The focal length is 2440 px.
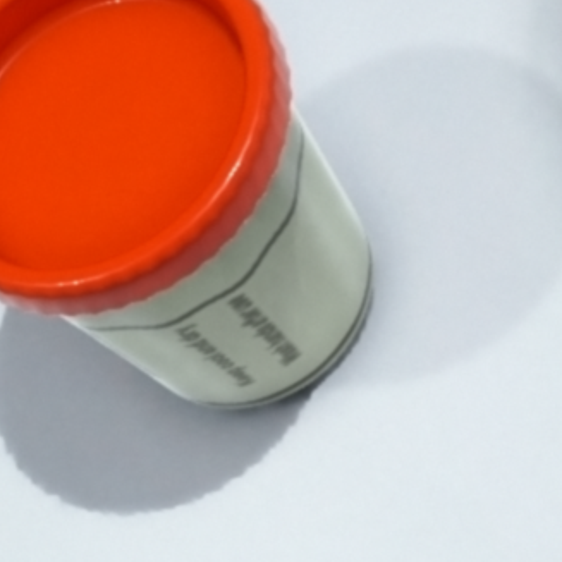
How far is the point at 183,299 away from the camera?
12.07 inches

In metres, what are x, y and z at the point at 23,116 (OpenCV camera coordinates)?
(-0.033, -0.021, 0.316)

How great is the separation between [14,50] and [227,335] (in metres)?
0.047

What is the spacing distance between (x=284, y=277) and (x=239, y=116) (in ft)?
0.098

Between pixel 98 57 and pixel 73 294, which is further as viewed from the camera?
pixel 98 57

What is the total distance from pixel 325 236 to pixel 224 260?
0.079 feet

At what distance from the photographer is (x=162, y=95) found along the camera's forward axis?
12.18 inches

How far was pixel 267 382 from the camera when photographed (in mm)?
335

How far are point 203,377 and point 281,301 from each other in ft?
0.060

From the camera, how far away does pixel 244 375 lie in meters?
0.331

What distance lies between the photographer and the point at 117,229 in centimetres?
30.3

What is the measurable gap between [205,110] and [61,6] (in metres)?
0.028

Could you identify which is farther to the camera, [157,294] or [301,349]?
[301,349]

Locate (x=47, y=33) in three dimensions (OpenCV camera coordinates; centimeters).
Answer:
(-3.1, -3.3, 32.0)

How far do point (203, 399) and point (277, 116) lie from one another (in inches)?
2.29

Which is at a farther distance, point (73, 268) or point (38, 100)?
point (38, 100)

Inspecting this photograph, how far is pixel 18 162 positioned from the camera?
1.028 feet

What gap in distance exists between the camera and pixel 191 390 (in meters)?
0.337

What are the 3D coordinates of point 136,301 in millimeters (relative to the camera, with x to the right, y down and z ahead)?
(-18, 2, 297)

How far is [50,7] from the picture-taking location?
1.048 feet

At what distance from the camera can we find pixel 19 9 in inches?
12.51
